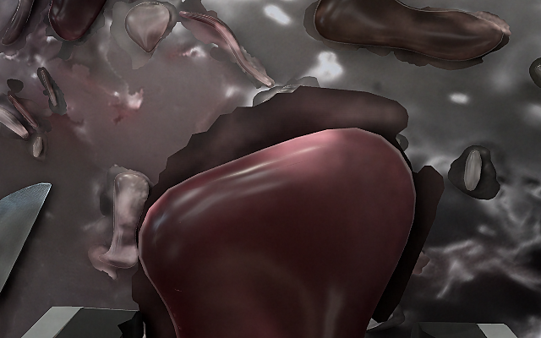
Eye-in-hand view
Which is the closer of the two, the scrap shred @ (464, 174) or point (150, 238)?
Point (150, 238)
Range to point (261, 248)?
About 72 millimetres
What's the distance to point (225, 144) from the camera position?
About 81 millimetres
